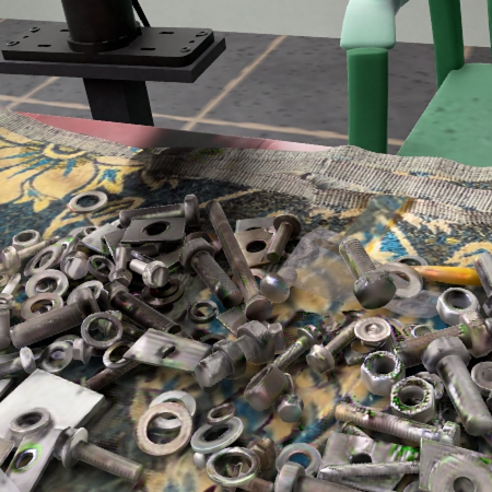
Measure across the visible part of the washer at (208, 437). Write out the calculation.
Real size ≈ 2.2 cm
Edge pixels: (190, 442), (242, 430)
Size in pixels = √((242 − 190)² + (442 − 430)²) = 53 px
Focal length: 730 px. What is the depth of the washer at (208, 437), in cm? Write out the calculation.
Distance = focal length × real size ÷ size in pixels = 730 × 2.2 ÷ 53 = 30.3 cm
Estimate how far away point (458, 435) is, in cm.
28.2
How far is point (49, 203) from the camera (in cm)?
47.1
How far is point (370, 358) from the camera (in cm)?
31.6
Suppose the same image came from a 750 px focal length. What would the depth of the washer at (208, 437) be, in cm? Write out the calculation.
Distance = focal length × real size ÷ size in pixels = 750 × 2.2 ÷ 53 = 31.1 cm
